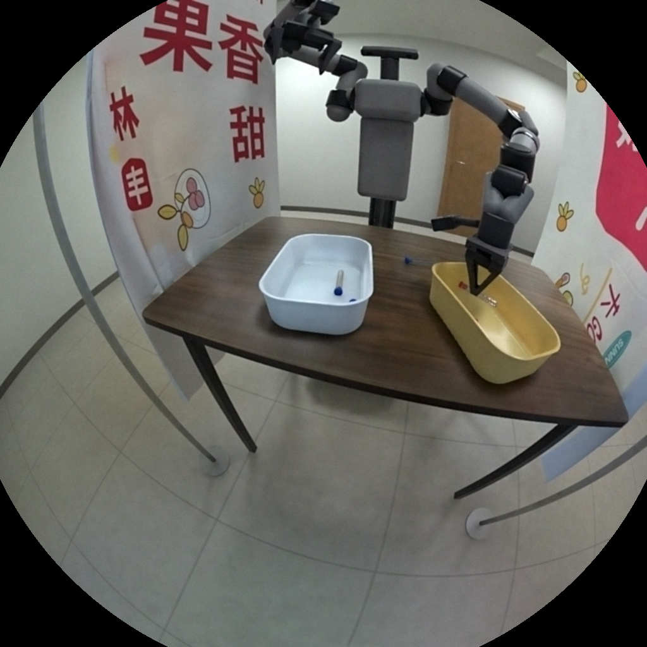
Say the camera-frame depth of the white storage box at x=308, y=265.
In this image, the depth of the white storage box at x=308, y=265 is roughly 51.4 cm.
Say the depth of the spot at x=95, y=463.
In this image, the depth of the spot at x=95, y=463 is roughly 70.1 cm.
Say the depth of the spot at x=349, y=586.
In this image, the depth of the spot at x=349, y=586 is roughly 48.9 cm.
